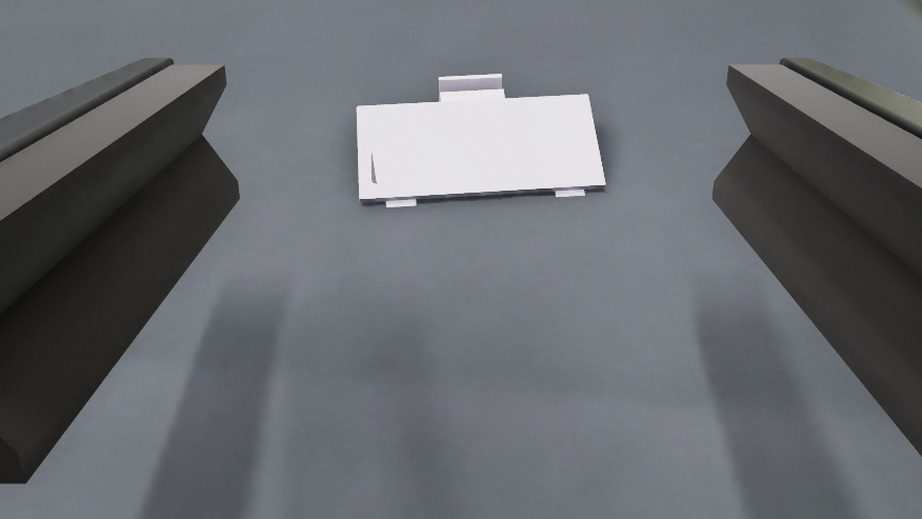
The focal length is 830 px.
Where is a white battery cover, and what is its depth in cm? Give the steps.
Pixel: (466, 128)
Endpoints: (357, 145), (595, 131)
Span in the image = √((595 - 357)² + (145 - 131)²) = 238 px
Real span ≈ 4.9 cm
Distance from the camera = focal length · real span / span in the image = 830 · 4.9 / 238 = 17.1 cm
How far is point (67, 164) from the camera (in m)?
0.074
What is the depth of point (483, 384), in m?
0.136
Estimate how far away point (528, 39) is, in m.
0.209
